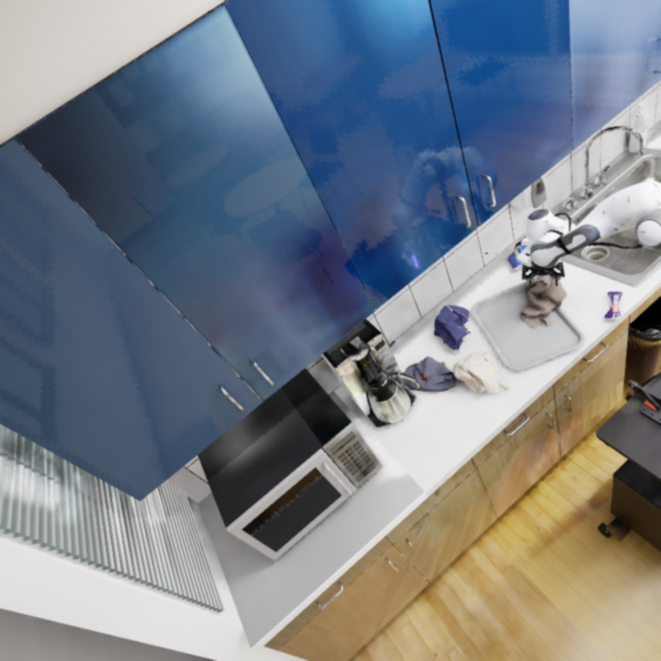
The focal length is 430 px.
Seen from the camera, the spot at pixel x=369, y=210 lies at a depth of 1.14 m.
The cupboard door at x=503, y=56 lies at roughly 1.13 m from the camera.
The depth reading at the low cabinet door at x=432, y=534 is 1.73 m.
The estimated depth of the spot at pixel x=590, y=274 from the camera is 1.79 m.
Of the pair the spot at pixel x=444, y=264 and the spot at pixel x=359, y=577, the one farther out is the spot at pixel x=444, y=264.
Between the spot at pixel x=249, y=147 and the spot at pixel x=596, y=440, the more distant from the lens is the spot at pixel x=596, y=440.
